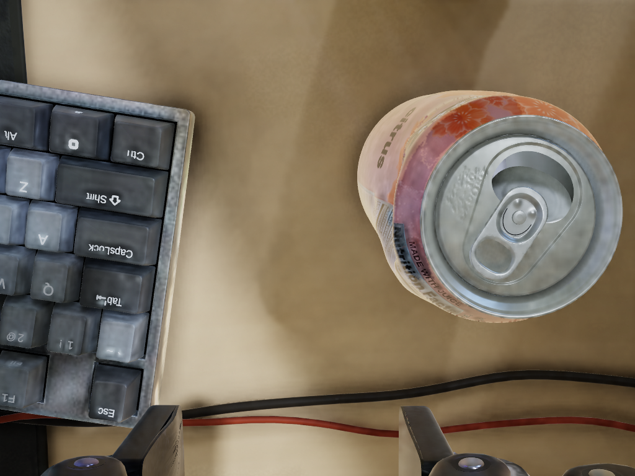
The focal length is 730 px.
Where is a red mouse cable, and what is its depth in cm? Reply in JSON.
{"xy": [229, 420], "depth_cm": 31.9}
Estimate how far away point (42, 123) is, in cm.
28.0
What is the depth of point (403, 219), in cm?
20.1
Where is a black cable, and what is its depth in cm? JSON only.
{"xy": [441, 388], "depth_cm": 32.0}
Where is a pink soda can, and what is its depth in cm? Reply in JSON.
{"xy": [504, 224], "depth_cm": 19.4}
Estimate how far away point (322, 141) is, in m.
0.306
